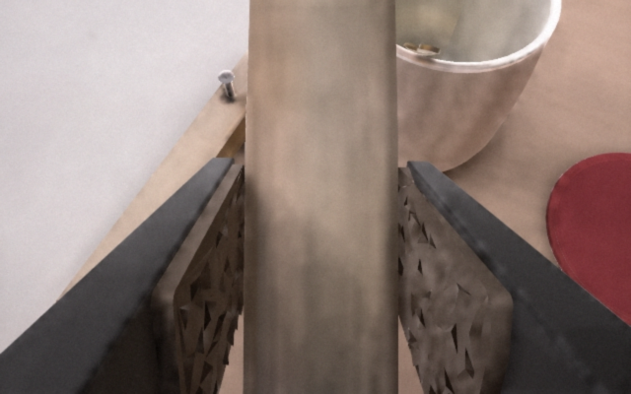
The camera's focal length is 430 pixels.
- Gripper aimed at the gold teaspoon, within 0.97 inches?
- No.
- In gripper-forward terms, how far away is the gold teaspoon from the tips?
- Around 2.6 inches.
